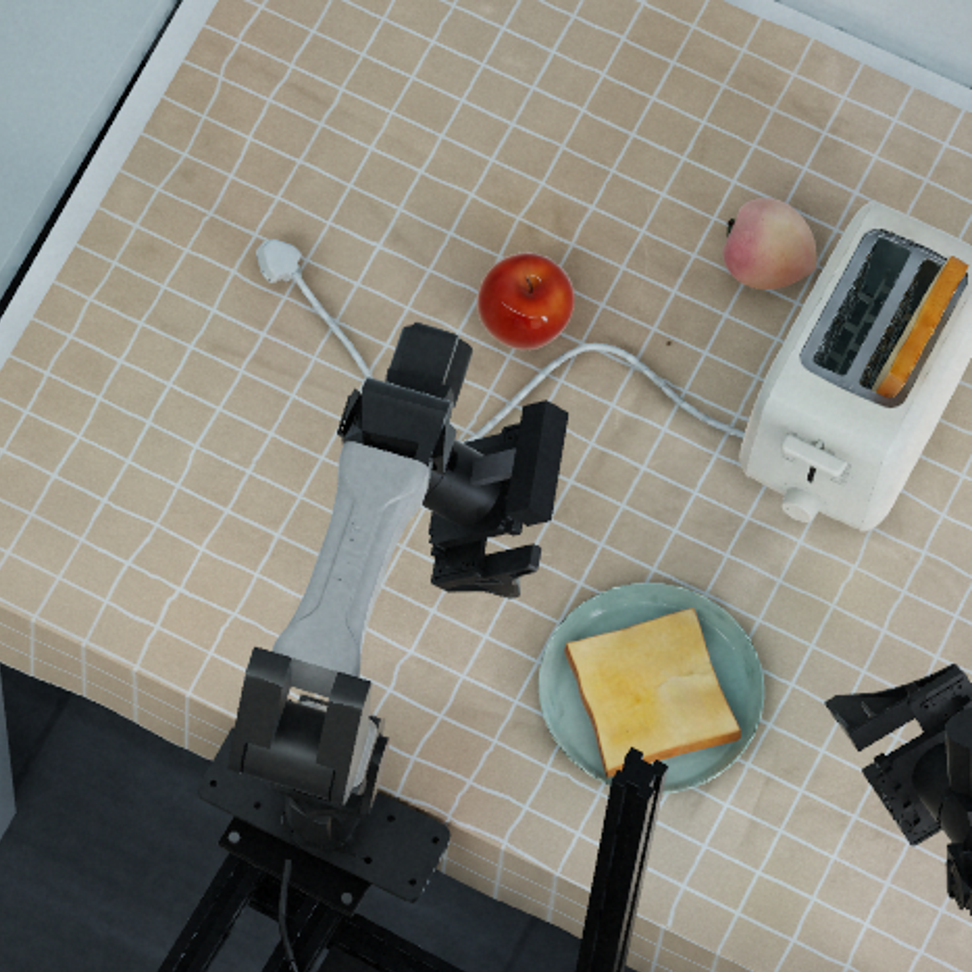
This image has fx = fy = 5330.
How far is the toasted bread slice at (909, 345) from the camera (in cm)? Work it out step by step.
Actual span ≈ 12.3 cm
Edges: (882, 395), (959, 260)
Span in the image = √((959 − 882)² + (395 − 260)²) = 155 px
Depth = focal length × actual span / span in the image = 5330 × 12.3 / 155 = 423.0 cm
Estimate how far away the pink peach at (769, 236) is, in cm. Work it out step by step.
Actual span ≈ 7.6 cm
Edges: (769, 198), (769, 289)
Span in the image = 289 − 198 = 91 px
Depth = focal length × actual span / span in the image = 5330 × 7.6 / 91 = 445.1 cm
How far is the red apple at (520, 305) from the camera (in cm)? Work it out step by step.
Actual span ≈ 8.0 cm
Edges: (491, 335), (559, 266)
Span in the image = √((559 − 491)² + (335 − 266)²) = 97 px
Depth = focal length × actual span / span in the image = 5330 × 8.0 / 97 = 439.6 cm
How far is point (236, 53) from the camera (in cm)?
456.2
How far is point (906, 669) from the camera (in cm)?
434.7
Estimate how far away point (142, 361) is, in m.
4.447
